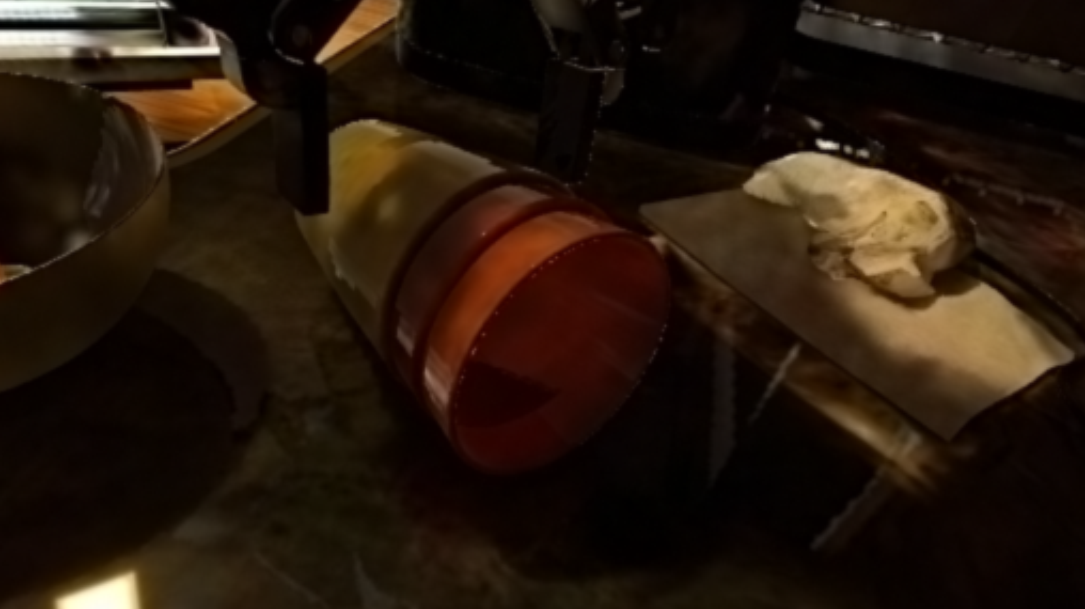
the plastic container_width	7.0 centimeters
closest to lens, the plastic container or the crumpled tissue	the plastic container
